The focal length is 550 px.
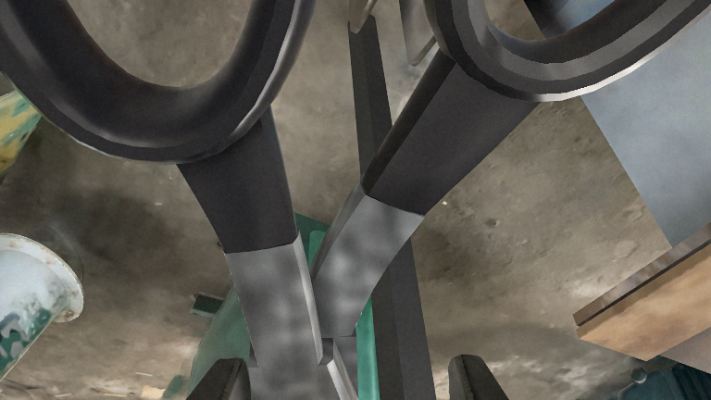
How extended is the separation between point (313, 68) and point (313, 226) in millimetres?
447

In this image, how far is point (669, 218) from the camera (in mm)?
236

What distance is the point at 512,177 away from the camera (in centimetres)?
150.0

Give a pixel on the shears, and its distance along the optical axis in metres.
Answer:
(308, 344), 0.086 metres

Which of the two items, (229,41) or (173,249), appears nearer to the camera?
(229,41)

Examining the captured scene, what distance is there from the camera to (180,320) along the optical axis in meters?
1.946

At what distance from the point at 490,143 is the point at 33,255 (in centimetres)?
142.0

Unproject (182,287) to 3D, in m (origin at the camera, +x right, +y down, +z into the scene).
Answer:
(-0.565, 0.286, 1.804)

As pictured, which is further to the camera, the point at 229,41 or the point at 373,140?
the point at 229,41

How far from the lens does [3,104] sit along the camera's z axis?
1040 millimetres

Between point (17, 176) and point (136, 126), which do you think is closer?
point (136, 126)

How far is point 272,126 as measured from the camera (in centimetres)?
6.9

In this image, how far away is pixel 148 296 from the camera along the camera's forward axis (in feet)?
6.021

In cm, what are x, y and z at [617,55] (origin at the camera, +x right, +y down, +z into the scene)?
(2.9, -1.6, 6.1)

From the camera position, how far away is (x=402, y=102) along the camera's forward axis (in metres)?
1.319

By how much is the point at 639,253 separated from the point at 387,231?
189.8 centimetres

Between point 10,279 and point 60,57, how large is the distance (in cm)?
137.2

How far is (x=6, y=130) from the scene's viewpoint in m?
1.161
